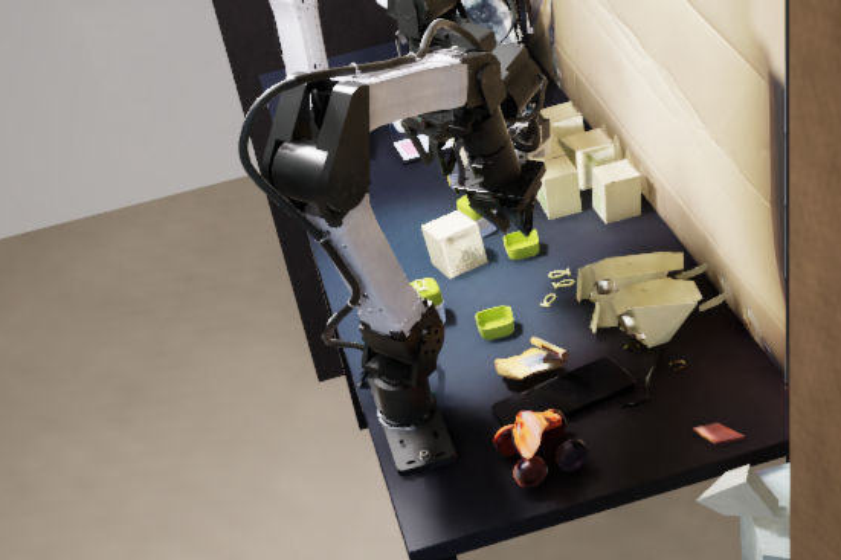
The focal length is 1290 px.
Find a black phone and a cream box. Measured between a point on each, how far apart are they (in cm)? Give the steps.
Black phone: at (571, 399), depth ≈ 151.4 cm
Cream box: at (625, 199), depth ≈ 180.7 cm
Offset in the image plane ≈ 28.2 cm
Depth offset = 180.7 − 151.4 = 29.3 cm
Straight-line distance = √(offset in the image plane² + depth offset²) = √(28.2² + 29.3²) = 40.7 cm
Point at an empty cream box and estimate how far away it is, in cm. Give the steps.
Location: (638, 302)
Opposite edges: (590, 325), (697, 304)
Size in the image = √((697 − 590)² + (325 − 304)²) = 109 px
Actual size ≈ 13.7 cm
Depth = focal length × actual size / size in the image = 1290 × 13.7 / 109 = 162.1 cm
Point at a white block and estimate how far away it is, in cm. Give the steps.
Location: (730, 489)
Opposite edges: (736, 515), (739, 467)
Size in the image = √((739 − 736)² + (515 − 467)²) = 48 px
Actual size ≈ 5.1 cm
Depth = focal length × actual size / size in the image = 1290 × 5.1 / 48 = 137.1 cm
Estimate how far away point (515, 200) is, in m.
1.556
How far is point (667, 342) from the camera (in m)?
1.590
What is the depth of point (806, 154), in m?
0.959
